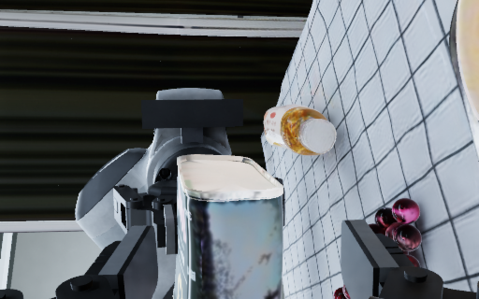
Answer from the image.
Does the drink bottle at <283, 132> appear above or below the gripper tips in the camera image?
above
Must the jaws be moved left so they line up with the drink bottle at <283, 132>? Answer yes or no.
no
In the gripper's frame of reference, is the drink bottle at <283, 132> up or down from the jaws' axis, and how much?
down by 2.3 centimeters
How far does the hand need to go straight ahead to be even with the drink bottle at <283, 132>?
around 37.2 centimeters
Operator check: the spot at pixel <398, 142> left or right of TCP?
right
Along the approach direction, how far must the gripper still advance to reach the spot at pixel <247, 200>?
around 4.8 centimeters
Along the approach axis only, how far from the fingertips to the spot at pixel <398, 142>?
around 22.2 centimeters
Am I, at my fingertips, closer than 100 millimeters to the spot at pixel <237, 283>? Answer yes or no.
yes
